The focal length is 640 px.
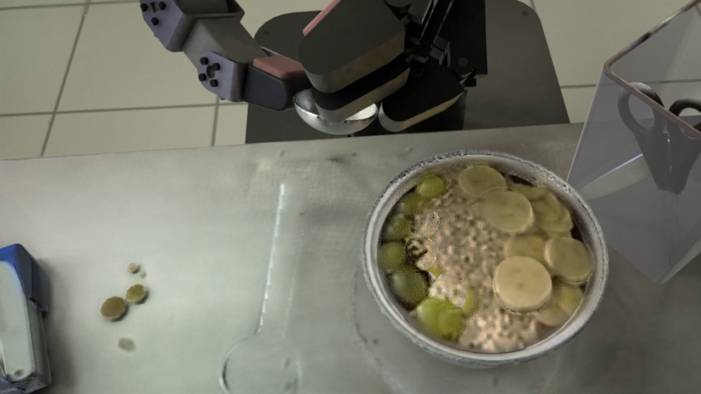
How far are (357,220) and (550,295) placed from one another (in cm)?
15.3

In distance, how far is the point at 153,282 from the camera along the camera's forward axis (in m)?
0.433

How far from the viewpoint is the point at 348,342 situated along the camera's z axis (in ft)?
1.312

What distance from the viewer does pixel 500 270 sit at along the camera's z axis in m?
0.342

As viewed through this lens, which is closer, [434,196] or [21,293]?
[434,196]

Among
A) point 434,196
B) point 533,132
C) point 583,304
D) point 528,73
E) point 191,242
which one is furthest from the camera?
point 528,73

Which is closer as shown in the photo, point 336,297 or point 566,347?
point 566,347

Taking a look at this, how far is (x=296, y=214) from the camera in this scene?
1.494ft

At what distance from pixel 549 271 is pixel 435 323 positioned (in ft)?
0.227

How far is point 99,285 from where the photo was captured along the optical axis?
0.434m

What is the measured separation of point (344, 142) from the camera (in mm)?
489

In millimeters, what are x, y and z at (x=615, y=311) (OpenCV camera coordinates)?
(166, 72, 399)

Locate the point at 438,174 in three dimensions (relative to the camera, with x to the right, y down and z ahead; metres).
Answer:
(0.055, -0.014, 0.396)

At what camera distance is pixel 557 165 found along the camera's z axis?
463mm

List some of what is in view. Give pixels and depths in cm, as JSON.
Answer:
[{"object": "banana slice", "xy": [511, 280], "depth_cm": 33.8}]

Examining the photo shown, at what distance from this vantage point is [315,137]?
104.6cm

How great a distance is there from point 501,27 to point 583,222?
2.854ft

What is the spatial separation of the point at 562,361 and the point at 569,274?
6.9cm
